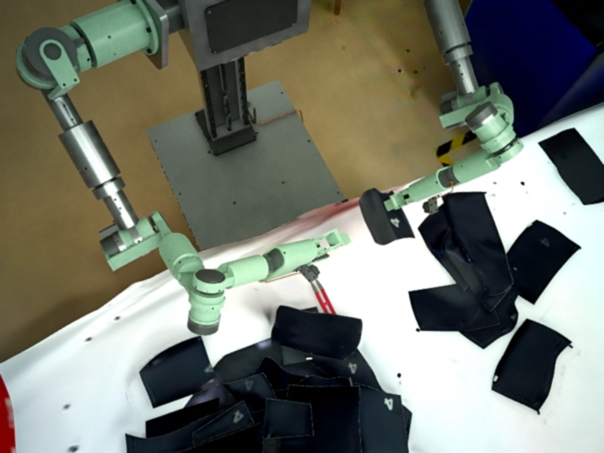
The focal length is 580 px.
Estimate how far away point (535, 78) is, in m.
2.16
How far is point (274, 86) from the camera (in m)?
2.20
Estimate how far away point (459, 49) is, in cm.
129.3
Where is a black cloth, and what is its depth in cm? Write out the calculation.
Location: (310, 329)
Opposite edges: (273, 324), (360, 341)
Apparent size = √((360 - 273)² + (341 - 324)²) = 89 px
Real size ≈ 22.0 cm
Depth = focal length × real size / apparent size = 580 × 22.0 / 89 = 143.4 cm
